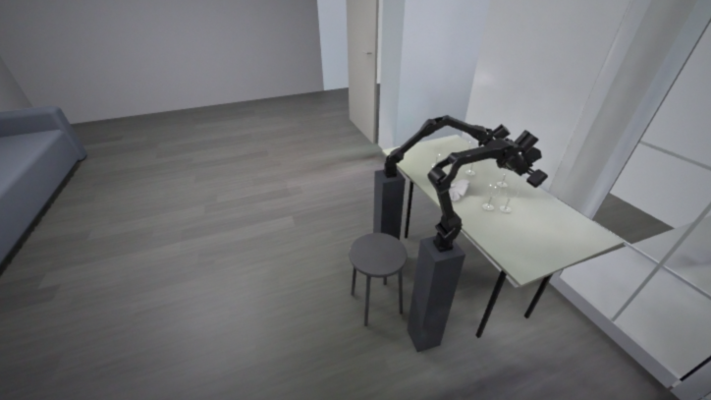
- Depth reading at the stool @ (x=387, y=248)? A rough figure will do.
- 1.7m
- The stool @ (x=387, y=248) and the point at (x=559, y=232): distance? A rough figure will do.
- 0.8m
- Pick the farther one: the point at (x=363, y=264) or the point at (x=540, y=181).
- the point at (x=363, y=264)
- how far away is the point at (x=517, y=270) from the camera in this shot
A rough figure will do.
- 1.2m
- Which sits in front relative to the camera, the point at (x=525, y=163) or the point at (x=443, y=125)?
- the point at (x=525, y=163)
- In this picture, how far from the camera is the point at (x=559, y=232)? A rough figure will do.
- 1.4m
